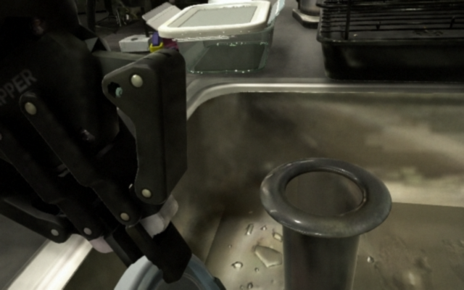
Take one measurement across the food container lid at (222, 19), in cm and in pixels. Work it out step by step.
True size ≈ 15.7 cm
Endpoints: (146, 23), (275, 17)
Size in the image = √((275 − 146)² + (23 − 17)²) = 129 px
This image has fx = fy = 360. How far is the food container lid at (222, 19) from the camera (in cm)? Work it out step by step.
Depth = focal length × true size ÷ size in the image = 360 × 15.7 ÷ 129 = 43.8 cm
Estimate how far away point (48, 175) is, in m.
0.153
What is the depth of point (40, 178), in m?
0.152
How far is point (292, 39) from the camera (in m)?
0.593
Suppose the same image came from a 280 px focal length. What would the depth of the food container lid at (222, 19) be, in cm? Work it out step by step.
Depth = focal length × true size ÷ size in the image = 280 × 15.7 ÷ 129 = 34.1 cm
